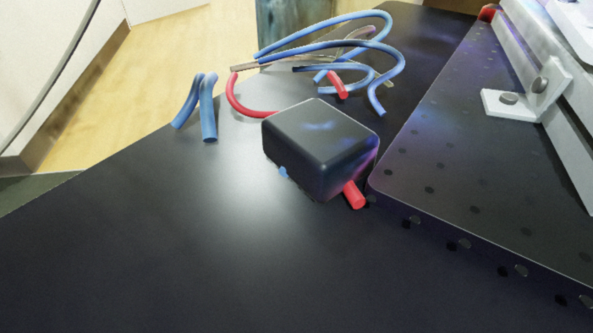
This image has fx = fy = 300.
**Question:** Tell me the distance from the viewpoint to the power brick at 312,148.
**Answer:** Approximately 16.5 cm

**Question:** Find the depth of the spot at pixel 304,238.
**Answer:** Approximately 16.0 cm

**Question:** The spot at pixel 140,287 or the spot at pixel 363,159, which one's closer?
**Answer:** The spot at pixel 140,287

